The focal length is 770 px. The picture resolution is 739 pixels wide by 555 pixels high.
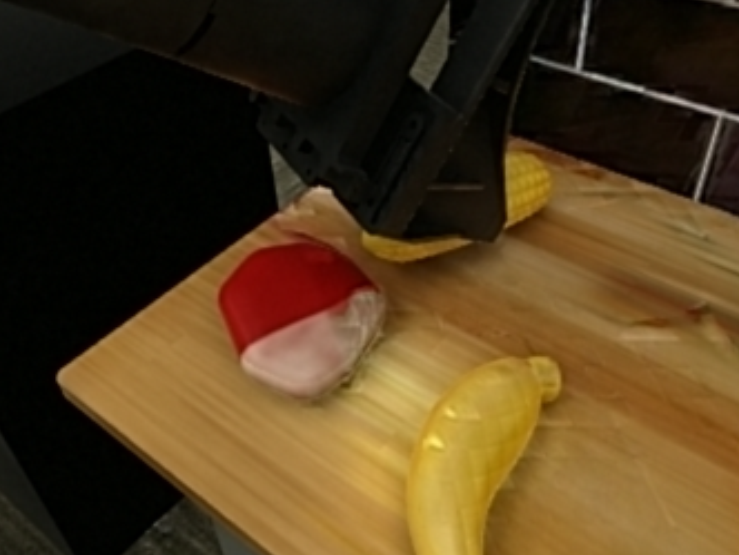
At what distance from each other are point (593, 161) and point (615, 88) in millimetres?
43

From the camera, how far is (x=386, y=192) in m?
0.257

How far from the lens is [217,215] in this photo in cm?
74.0

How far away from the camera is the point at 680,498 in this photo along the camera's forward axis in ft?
0.826

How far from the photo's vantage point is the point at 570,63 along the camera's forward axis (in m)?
0.365

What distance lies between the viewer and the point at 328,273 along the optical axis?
0.312 m

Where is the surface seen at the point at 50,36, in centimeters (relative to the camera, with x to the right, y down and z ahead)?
(-26.0, -19.6, 62.0)

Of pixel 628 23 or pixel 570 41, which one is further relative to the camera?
pixel 570 41

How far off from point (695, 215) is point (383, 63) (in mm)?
191

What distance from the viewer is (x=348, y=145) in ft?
0.826

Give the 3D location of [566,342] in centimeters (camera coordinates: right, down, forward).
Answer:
(7.7, 2.5, 30.3)

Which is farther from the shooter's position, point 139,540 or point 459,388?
point 139,540

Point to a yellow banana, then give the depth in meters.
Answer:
(450,511), 0.224 meters

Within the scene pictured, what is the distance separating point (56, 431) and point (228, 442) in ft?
1.577

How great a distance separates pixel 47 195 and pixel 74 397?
332 mm

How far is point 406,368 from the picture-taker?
296mm

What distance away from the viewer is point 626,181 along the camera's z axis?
37.8cm

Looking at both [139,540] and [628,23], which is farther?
[139,540]
